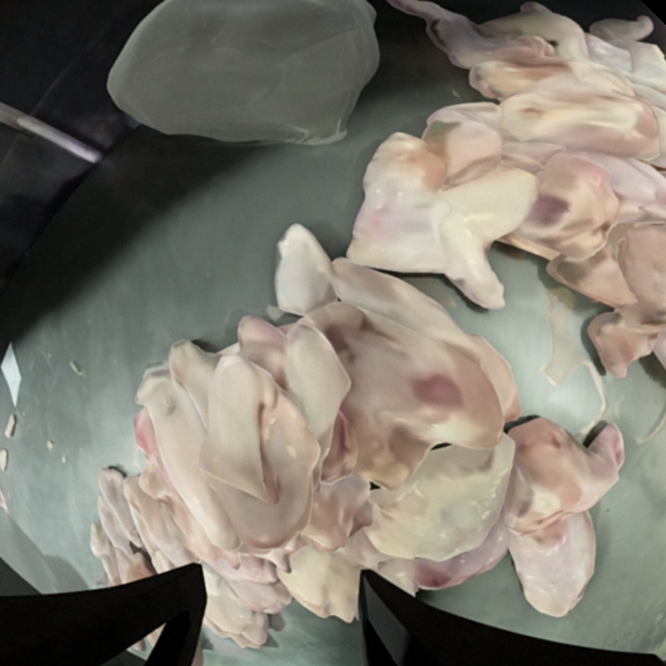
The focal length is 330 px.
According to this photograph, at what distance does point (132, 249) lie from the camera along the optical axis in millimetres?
292

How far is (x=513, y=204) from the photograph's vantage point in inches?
5.04

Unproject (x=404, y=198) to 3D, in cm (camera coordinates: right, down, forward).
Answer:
(4.0, -7.4, 17.1)

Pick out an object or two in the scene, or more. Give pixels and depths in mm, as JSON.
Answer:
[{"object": "translucent plastic bag", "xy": [219, 87], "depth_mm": 171}, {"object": "pink chicken wing", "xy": [545, 568], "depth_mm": 121}, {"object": "small chicken wing", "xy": [574, 478], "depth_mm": 118}, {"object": "raw chicken", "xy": [369, 287], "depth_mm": 175}]

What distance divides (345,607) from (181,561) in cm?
12.3

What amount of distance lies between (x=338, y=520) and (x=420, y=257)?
0.459ft

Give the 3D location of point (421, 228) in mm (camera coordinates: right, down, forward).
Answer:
(46, -55, 164)

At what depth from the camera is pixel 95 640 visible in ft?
0.077

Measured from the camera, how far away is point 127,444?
261 mm

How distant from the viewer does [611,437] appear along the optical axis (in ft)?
0.414

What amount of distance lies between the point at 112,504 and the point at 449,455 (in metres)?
0.294

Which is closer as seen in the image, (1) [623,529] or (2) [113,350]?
(1) [623,529]

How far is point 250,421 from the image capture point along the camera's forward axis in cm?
10.3

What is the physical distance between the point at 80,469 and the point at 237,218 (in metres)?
0.340

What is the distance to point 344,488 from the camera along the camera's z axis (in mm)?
157

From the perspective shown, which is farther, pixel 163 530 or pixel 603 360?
pixel 163 530

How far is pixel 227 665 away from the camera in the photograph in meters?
0.193

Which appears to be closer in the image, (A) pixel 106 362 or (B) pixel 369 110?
(B) pixel 369 110
